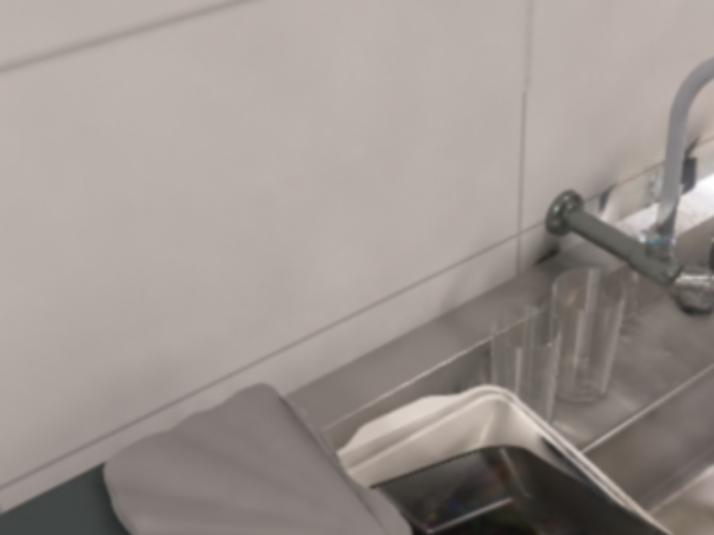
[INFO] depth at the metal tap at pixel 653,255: 90 centimeters
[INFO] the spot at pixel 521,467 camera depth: 84 centimeters
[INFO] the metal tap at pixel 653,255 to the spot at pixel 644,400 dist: 16 centimeters
